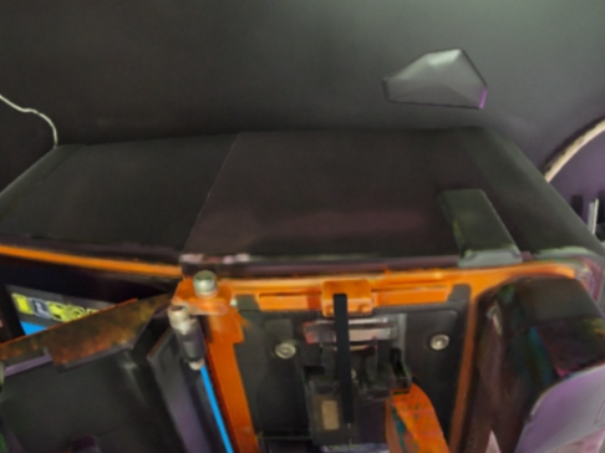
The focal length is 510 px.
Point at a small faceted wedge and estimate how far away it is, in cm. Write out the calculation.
Position in the image: (451, 71)
Opposite edges: (390, 72), (482, 79)
Span in the image = √((482 − 390)² + (79 − 72)²) = 92 px
Real span ≈ 3.5 cm
Distance = focal length × real span / span in the image = 510 × 3.5 / 92 = 19.4 cm
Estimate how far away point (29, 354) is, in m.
0.086
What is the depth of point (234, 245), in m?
0.114
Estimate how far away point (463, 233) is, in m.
0.118
